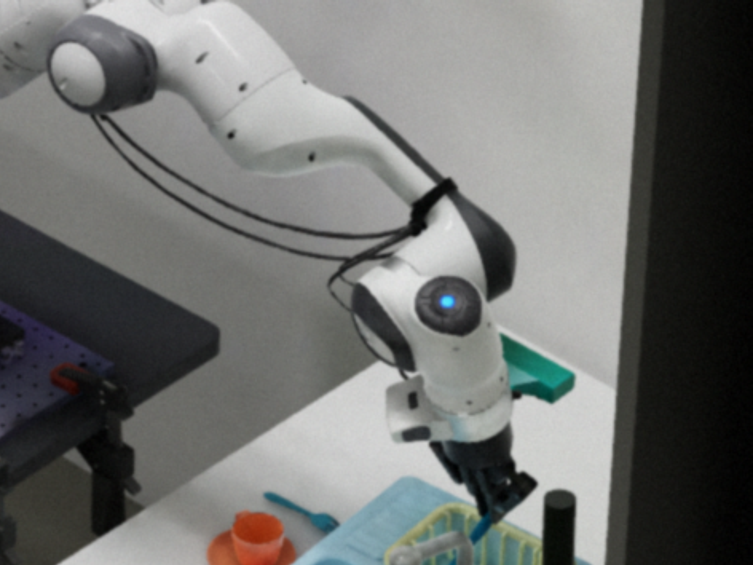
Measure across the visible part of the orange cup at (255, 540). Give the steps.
Real span ≈ 5.7 cm
Edge pixels: (232, 536), (282, 545)
Span in the image = √((282 − 232)² + (545 − 536)²) = 51 px
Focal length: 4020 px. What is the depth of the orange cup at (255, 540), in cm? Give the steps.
Depth = focal length × real span ÷ span in the image = 4020 × 5.7 ÷ 51 = 449.3 cm
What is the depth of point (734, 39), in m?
2.570
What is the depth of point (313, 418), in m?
4.734
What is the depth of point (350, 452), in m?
4.687
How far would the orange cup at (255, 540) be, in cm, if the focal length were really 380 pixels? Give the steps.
Depth = focal length × real span ÷ span in the image = 380 × 5.7 ÷ 51 = 42.5 cm
